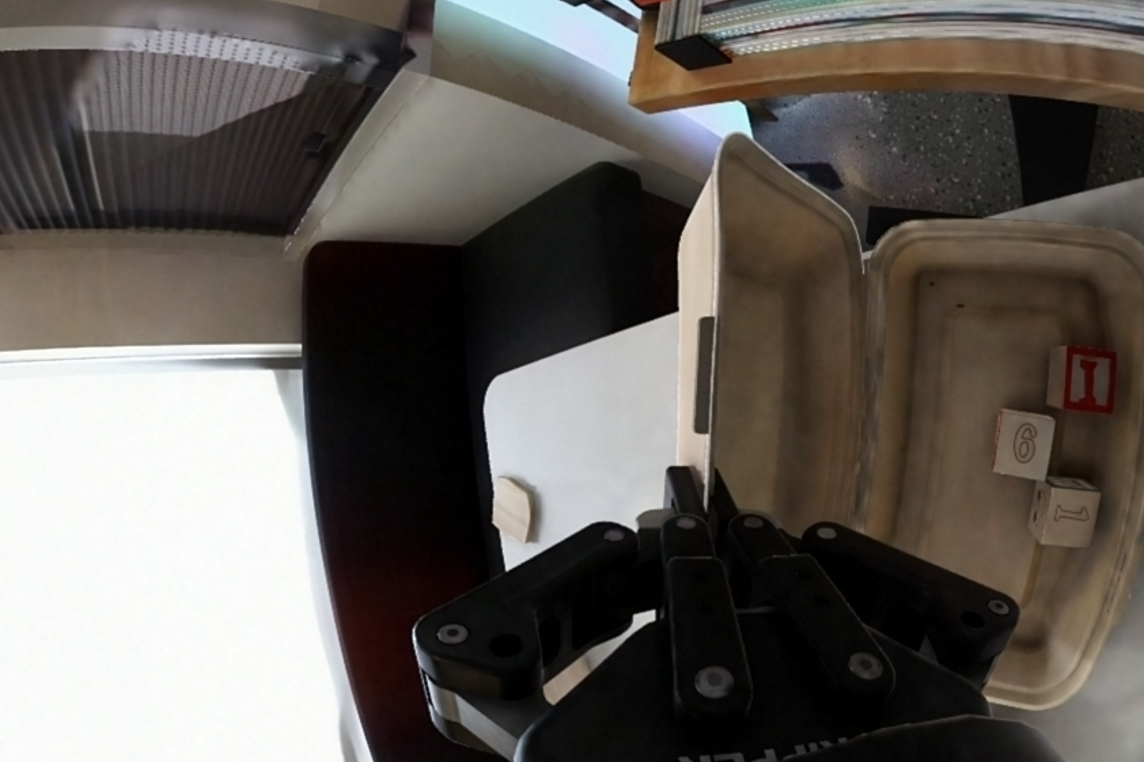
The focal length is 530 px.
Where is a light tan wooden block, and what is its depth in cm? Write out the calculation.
Location: (510, 499)
Endpoints: (514, 478), (514, 539)
Size in the image = 539 − 478 = 61 px
True size ≈ 6.8 cm
Depth = focal length × true size ÷ size in the image = 530 × 6.8 ÷ 61 = 59.1 cm
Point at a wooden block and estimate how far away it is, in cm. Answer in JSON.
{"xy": [1035, 435], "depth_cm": 19.0}
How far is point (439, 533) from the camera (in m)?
1.043
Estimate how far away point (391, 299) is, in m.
1.025
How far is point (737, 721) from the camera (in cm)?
6.5
